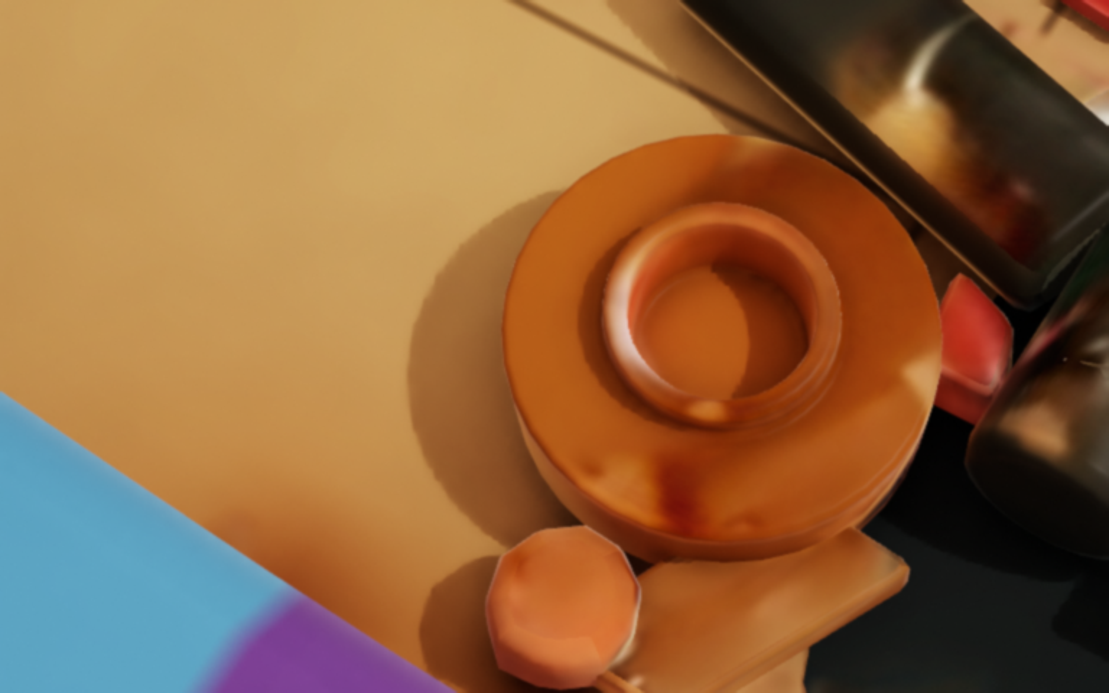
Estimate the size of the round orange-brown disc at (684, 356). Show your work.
Actual size: about 14.9 cm
Opposite edges: (512, 400), (935, 294)
Size in pixels = sqrt((935 - 512)^2 + (400 - 294)^2) = 436 px
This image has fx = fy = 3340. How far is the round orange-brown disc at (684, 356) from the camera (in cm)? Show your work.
Distance from the camera = focal length * actual size / size in pixels = 3340 * 14.9 / 436 = 114.1 cm
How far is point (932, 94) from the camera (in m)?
1.170
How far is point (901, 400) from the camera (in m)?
1.123
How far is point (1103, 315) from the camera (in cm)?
111.2
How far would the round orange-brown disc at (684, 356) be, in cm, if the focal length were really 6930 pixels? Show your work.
Distance from the camera = focal length * actual size / size in pixels = 6930 * 14.9 / 436 = 236.8 cm
